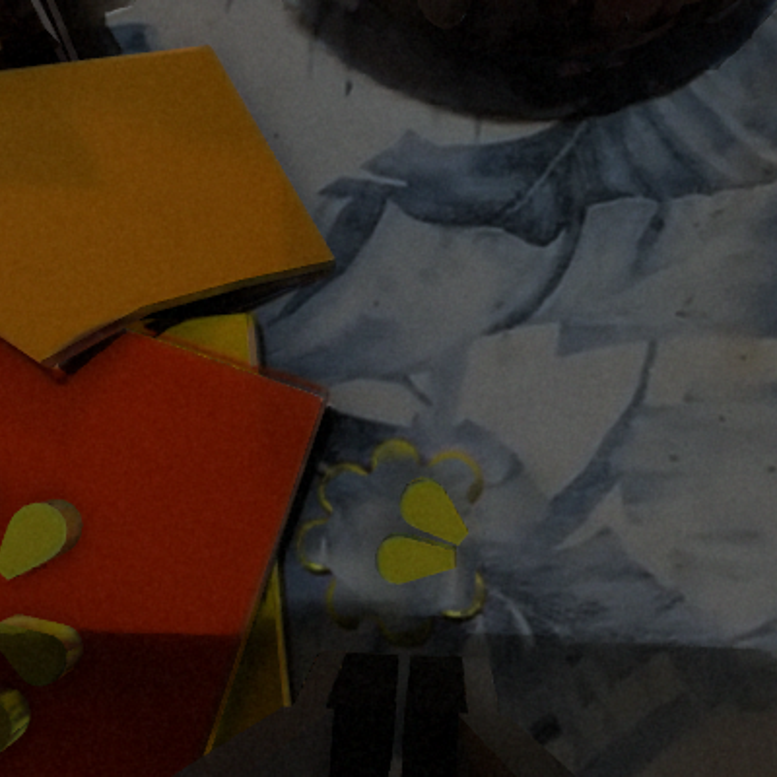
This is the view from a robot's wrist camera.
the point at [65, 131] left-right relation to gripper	left
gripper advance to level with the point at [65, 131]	15 millimetres
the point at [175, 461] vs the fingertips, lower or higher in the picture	higher
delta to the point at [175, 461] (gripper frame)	left: 56 millimetres, then up: 42 millimetres, then forward: 17 millimetres
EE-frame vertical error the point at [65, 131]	up: 123 millimetres
